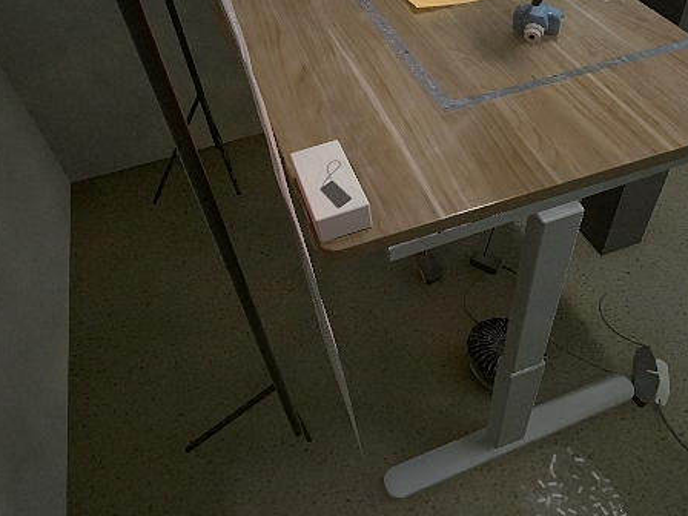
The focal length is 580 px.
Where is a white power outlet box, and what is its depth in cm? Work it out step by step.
Location: (335, 211)
Endpoints: (304, 201), (357, 180)
Size in the image = sqrt((357 - 304)^2 + (201 - 180)^2) = 57 px
Actual size ≈ 7.4 cm
Distance = focal length * actual size / size in the image = 580 * 7.4 / 57 = 75.3 cm
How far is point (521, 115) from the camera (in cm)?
89.3
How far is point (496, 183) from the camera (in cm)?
79.6
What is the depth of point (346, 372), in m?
1.583
